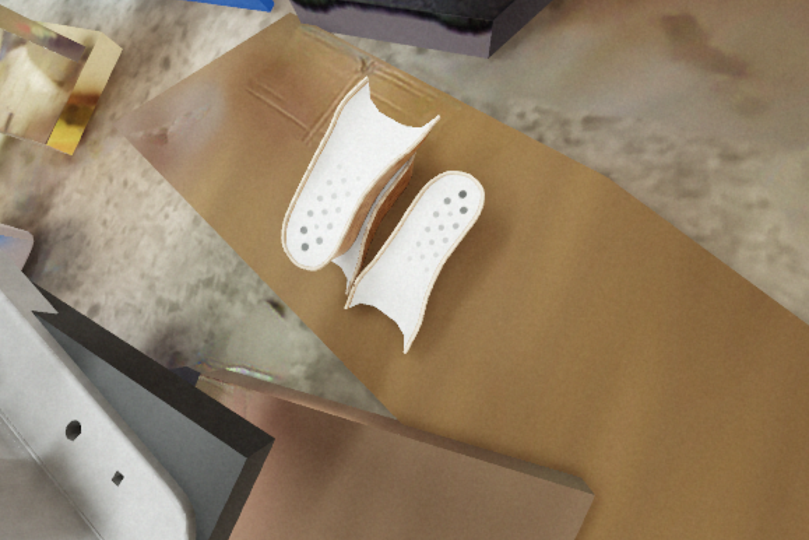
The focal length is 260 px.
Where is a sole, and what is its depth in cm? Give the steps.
Location: (433, 209)
Edge pixels: (384, 311), (458, 170)
Apparent size = √((458 - 384)² + (311 - 170)²) = 159 px
Real size ≈ 15.4 cm
Distance = focal length × real size / apparent size = 260 × 15.4 / 159 = 25.2 cm
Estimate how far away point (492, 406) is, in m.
0.26
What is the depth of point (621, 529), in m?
0.23
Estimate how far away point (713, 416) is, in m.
0.23
